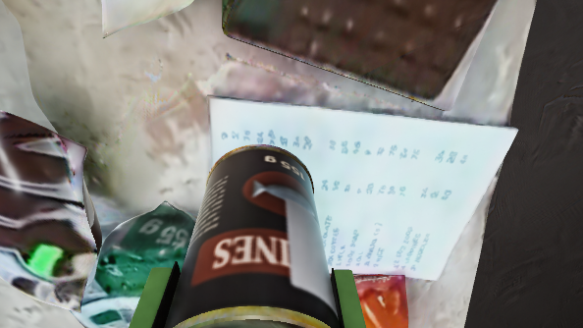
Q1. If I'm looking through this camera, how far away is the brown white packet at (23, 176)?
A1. The z-distance from the camera to the brown white packet at (23, 176) is 154 mm.

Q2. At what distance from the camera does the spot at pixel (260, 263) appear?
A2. The spot at pixel (260, 263) has a depth from the camera of 87 mm.

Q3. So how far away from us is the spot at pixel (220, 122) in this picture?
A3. Seen from the camera, the spot at pixel (220, 122) lies at a depth of 195 mm.

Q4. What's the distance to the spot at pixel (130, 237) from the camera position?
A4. Measured from the camera, the spot at pixel (130, 237) is 219 mm away.

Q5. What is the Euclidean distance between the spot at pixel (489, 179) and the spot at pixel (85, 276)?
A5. The segment joining the spot at pixel (489, 179) and the spot at pixel (85, 276) has a length of 288 mm.

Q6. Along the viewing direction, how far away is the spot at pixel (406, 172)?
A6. As far as I can tell, the spot at pixel (406, 172) is 224 mm from the camera.

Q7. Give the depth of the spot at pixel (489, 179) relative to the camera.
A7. In camera coordinates, the spot at pixel (489, 179) has a depth of 231 mm.

